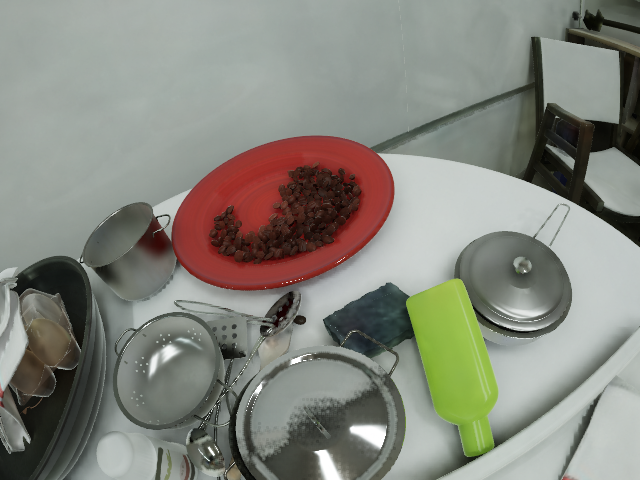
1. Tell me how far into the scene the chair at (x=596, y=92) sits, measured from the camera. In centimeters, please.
79.5 centimeters
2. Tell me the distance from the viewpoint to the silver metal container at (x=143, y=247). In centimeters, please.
27.1 centimeters
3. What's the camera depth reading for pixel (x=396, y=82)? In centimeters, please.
65.1 centimeters
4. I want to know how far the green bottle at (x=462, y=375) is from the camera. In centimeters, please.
16.3 centimeters
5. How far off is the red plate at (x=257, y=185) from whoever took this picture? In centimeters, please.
40.3 centimeters
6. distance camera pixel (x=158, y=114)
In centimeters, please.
44.6 centimeters
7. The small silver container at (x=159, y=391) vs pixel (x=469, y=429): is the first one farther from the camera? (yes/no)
yes
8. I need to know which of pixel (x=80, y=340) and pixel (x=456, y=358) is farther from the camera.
pixel (x=80, y=340)
